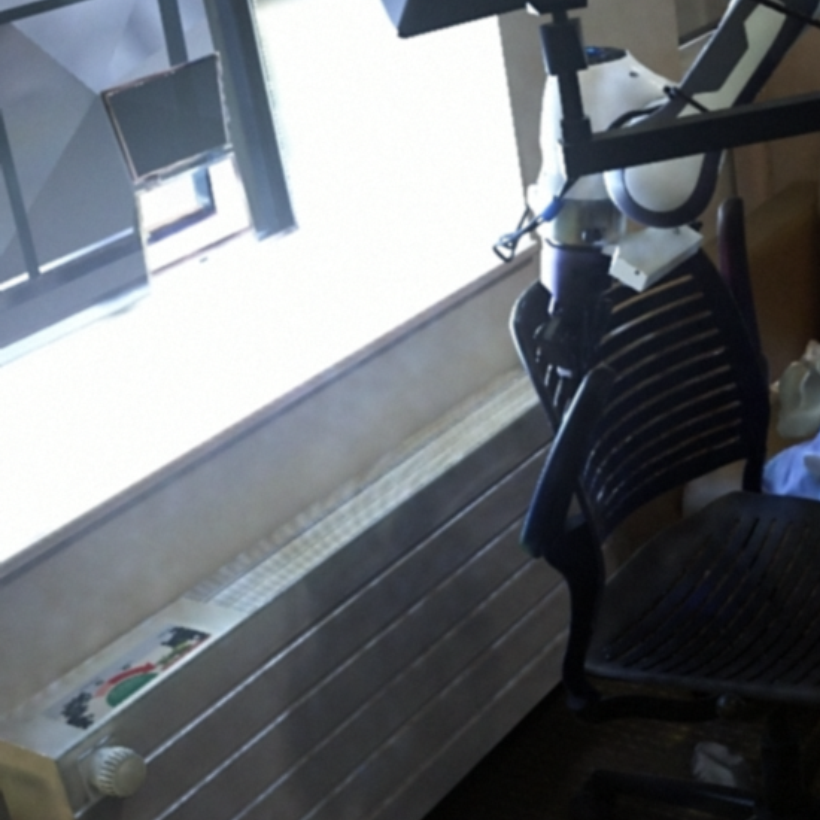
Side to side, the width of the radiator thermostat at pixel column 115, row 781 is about 0.2 ft.
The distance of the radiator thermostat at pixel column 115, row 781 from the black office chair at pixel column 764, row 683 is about 2.4 ft.
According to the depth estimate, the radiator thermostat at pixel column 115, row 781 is 5.3 ft from the camera.
